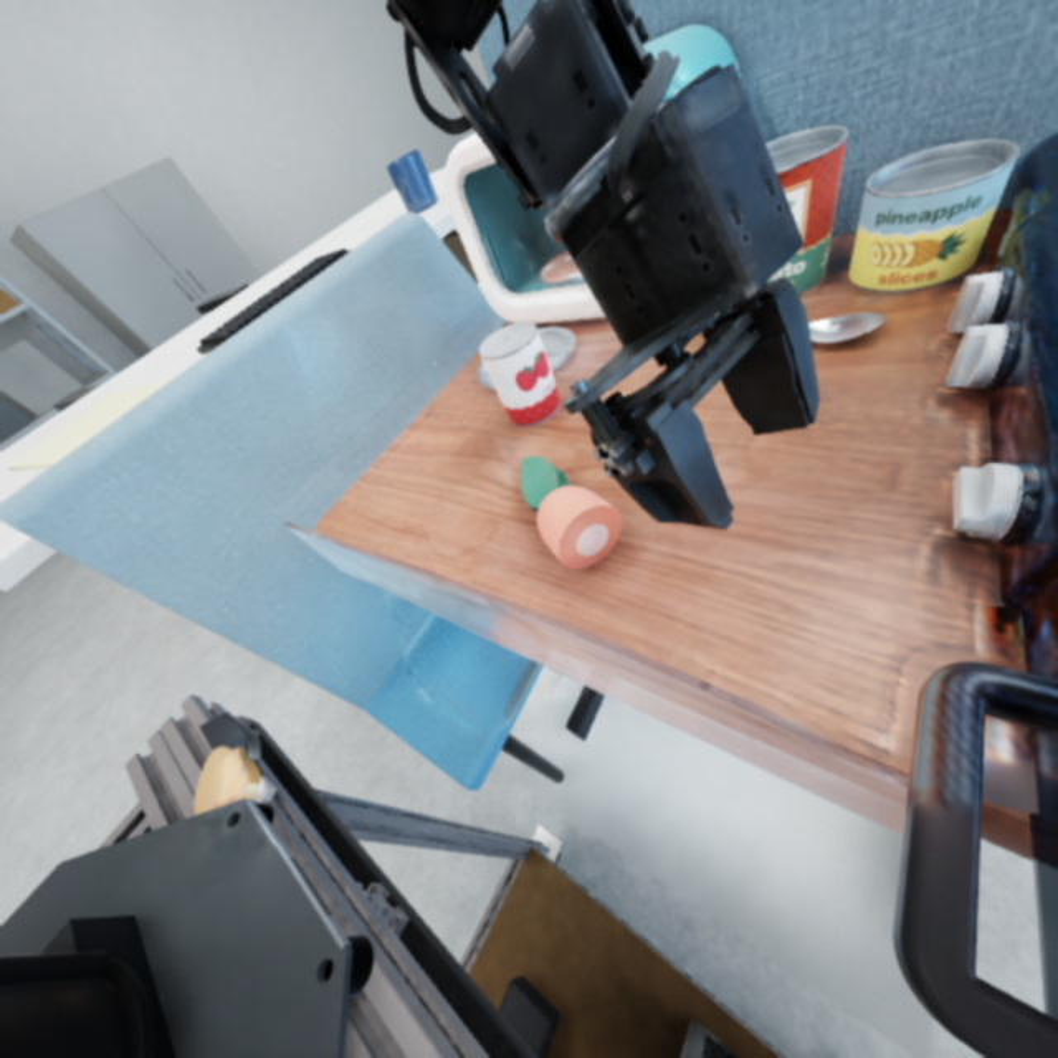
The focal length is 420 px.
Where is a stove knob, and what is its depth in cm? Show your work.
Pixel: (974, 503)
Endpoints: (985, 464), (985, 538)
Size in the image = 538 - 464 = 74 px
Physical size ≈ 2.8 cm
Depth = focal length × physical size / size in the image = 420 × 2.8 / 74 = 15.9 cm
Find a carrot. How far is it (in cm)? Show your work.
Pixel: (587, 514)
Endpoints: (543, 538), (580, 486)
Size in the image = √((580 - 543)² + (538 - 486)²) = 64 px
Physical size ≈ 3.3 cm
Depth = focal length × physical size / size in the image = 420 × 3.3 / 64 = 21.7 cm
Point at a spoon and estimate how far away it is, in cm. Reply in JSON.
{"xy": [845, 324], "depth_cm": 26.5}
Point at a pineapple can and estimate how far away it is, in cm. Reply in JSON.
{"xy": [911, 204], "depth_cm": 23.8}
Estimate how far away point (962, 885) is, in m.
0.093
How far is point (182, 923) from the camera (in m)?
0.138
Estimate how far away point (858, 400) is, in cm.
22.8
